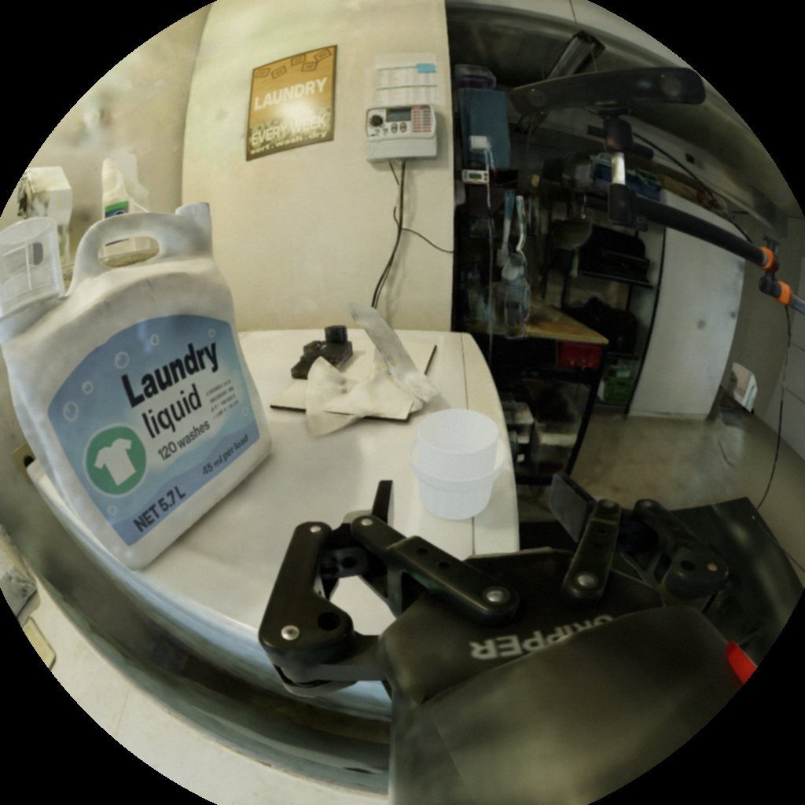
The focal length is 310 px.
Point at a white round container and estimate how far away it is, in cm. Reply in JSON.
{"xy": [465, 443], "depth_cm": 24.9}
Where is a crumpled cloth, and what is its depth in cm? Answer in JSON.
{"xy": [322, 386], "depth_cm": 38.3}
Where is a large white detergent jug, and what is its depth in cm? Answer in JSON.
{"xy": [125, 407], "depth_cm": 13.7}
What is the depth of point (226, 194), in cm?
68.5
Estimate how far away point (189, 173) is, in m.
0.644
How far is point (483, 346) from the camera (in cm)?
110.8
